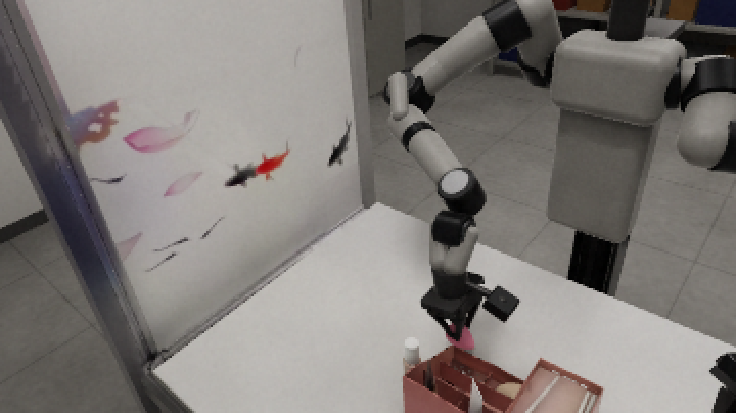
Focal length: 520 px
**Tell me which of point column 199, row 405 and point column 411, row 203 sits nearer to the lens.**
point column 199, row 405

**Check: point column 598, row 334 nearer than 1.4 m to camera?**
Yes

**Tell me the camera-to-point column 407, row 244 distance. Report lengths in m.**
1.30

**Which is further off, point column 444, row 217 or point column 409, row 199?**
point column 409, row 199

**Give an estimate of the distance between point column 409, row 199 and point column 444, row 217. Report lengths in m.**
1.97

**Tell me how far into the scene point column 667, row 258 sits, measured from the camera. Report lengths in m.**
2.29

